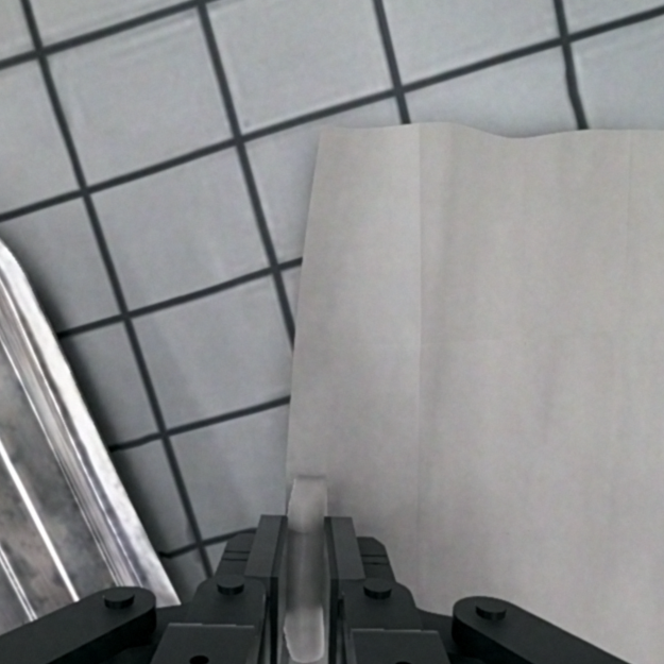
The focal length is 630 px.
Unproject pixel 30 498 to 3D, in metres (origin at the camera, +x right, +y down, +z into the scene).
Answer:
(-0.096, 0.053, 0.190)

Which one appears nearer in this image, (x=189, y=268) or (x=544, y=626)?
(x=544, y=626)

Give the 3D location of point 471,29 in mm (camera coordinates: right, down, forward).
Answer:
(38, -83, 188)

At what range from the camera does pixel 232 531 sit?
0.20 meters

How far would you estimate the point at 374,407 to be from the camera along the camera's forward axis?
0.527 feet

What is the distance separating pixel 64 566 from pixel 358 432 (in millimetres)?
110

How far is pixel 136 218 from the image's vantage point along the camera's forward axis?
0.19 meters

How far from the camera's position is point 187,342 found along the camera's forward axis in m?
0.19

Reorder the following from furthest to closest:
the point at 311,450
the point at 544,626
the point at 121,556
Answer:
the point at 121,556 → the point at 311,450 → the point at 544,626

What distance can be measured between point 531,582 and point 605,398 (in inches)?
2.29

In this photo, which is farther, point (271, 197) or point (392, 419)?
point (271, 197)

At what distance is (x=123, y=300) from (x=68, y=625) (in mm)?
116

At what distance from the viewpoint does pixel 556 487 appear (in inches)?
7.22

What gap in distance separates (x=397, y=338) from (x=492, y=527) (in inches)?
2.47

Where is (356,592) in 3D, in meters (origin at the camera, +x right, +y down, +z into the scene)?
(0.004, 0.046, 0.107)

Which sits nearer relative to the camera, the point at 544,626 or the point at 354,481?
the point at 544,626

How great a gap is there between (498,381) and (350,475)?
50 mm

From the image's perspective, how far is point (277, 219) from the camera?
0.19 metres

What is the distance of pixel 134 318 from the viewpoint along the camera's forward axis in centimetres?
19.1

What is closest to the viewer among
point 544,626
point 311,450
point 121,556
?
point 544,626

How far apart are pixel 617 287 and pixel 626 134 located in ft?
0.14

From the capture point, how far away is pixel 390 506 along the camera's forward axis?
0.16m

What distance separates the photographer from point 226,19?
186mm
